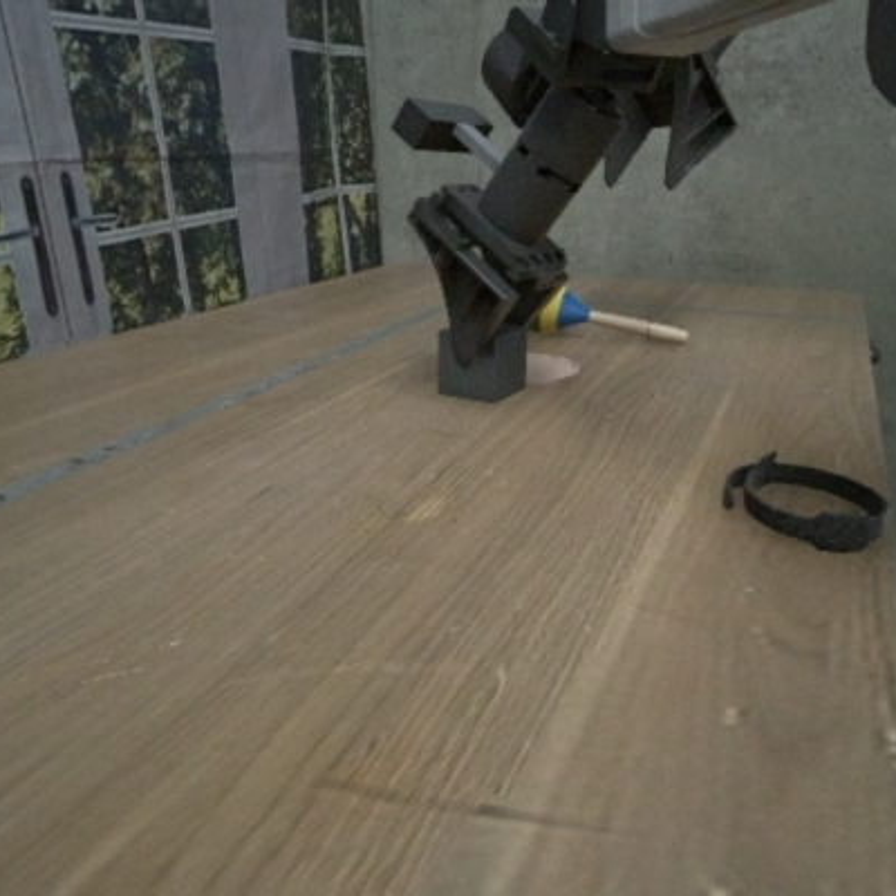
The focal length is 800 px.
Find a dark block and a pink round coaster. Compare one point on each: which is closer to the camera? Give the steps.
Dark block: pixel (500, 350), depth ≈ 60.7 cm
Pink round coaster: pixel (552, 368), depth ≈ 70.3 cm
Comparison: 60.7 < 70.3
Closer: dark block
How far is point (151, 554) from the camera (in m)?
0.388
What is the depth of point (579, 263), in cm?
125.1
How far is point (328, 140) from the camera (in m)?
1.178
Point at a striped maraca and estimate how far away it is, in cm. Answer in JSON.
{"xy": [567, 308], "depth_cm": 82.1}
